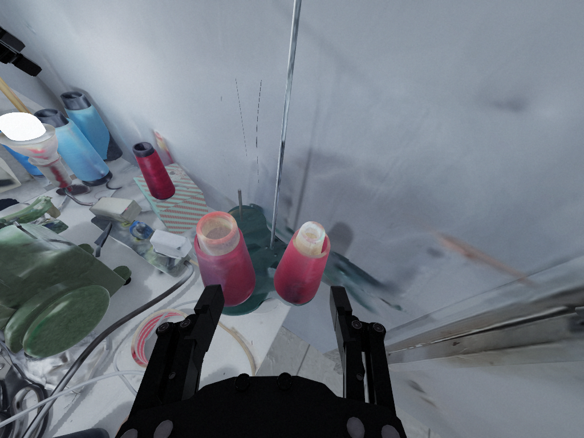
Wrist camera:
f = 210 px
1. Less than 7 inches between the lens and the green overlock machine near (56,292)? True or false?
false
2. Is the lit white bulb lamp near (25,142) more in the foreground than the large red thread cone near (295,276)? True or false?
false
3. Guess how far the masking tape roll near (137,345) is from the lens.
13.4 inches
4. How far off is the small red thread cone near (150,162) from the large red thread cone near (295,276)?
13.1 inches
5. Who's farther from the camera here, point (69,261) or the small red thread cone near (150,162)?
the small red thread cone near (150,162)
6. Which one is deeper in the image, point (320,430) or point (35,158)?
point (35,158)
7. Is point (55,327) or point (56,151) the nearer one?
point (55,327)
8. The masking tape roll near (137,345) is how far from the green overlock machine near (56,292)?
5.5 inches
